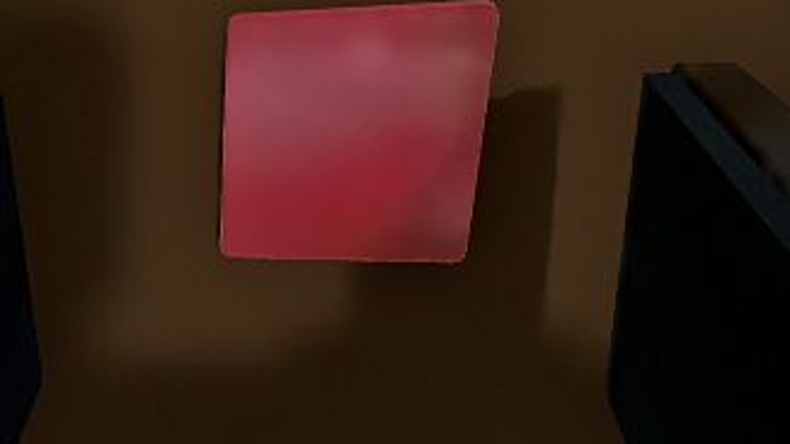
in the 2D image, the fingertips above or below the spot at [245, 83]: below
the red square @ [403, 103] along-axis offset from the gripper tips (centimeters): 2
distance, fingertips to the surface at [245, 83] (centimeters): 2
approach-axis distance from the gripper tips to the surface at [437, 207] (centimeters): 2
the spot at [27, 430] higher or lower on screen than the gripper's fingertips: lower
